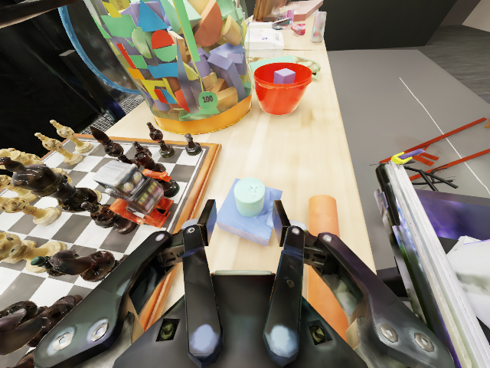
Relative to my gripper, is the dark brown bishop at pixel (117, 148) on the left or the right? left
fingertips—the red plastic bowl at pixel (283, 95) distance? about 11.9 inches
At what distance from the camera does the tan pawn at pixel (58, 146) appear? about 10.3 inches
Compute the lateral displacement of the mint green foam cylinder at pixel (252, 194) from the center of the fingertips. right: 0.4 inches
How far left/right must the TCP travel to sit in line with the tan pawn at pixel (58, 146)? left: 13.0 inches
Looking at the gripper, is point (322, 118) off to its left or its right? right
